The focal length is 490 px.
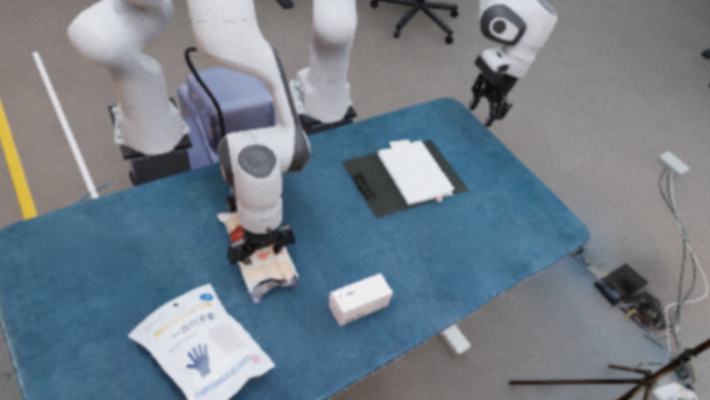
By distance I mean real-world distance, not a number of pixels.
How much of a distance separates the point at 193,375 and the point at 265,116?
87.8 cm

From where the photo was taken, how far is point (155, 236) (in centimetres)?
120.8

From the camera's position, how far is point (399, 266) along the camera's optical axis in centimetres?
123.4

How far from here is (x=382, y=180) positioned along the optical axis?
1.421 meters

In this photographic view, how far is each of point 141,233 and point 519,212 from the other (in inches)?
39.81

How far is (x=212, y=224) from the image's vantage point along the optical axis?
1.251 m

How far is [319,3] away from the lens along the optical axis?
1.273 m

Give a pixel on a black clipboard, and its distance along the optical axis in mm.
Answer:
(371, 175), 1427 mm

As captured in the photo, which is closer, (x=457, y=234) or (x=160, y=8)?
(x=160, y=8)

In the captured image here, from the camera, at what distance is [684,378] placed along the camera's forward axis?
74.72 inches

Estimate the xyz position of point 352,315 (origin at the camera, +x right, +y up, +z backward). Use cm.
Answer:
(-0.4, -26.3, -109.6)

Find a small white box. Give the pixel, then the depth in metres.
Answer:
(357, 305), 1.078 metres

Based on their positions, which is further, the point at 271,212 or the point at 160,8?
the point at 160,8

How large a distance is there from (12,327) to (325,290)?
2.039 ft

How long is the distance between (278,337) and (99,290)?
15.52 inches

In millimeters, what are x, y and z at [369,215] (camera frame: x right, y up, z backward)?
(44, -44, -1333)

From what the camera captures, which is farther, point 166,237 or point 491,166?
point 491,166

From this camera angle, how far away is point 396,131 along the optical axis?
157.3 centimetres

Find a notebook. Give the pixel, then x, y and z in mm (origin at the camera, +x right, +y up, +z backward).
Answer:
(412, 169), at (173, 87, -1444)

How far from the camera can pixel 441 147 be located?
5.096ft
